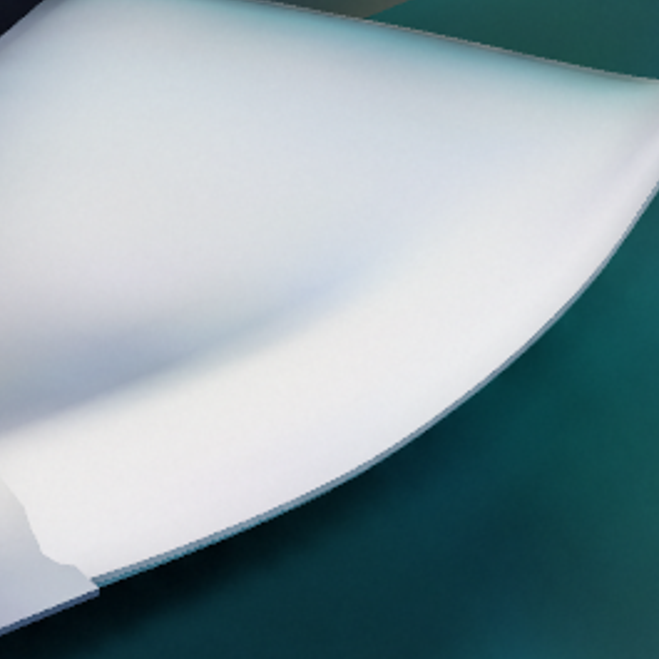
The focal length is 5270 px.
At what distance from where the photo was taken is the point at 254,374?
476 millimetres

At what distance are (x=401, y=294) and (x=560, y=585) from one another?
3.7 cm

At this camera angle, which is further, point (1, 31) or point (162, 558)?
point (1, 31)

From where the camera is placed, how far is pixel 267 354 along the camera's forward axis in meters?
0.479

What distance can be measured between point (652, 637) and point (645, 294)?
4.3 cm

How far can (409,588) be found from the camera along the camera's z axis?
0.502 meters

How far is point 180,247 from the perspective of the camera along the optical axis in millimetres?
498

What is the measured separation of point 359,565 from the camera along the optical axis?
0.504m

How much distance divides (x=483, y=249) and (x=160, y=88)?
0.049m

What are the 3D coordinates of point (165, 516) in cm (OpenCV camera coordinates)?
(-1.4, 1.6, 45.9)

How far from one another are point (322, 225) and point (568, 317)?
38 millimetres

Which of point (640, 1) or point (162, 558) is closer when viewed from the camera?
point (162, 558)

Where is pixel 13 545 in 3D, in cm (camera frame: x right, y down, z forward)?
(-2.7, 1.9, 45.7)

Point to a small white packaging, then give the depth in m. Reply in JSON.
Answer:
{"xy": [257, 254], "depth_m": 0.495}

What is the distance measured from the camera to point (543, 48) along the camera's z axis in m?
0.548

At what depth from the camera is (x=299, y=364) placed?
1.562 feet

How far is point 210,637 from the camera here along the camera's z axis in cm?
49.8
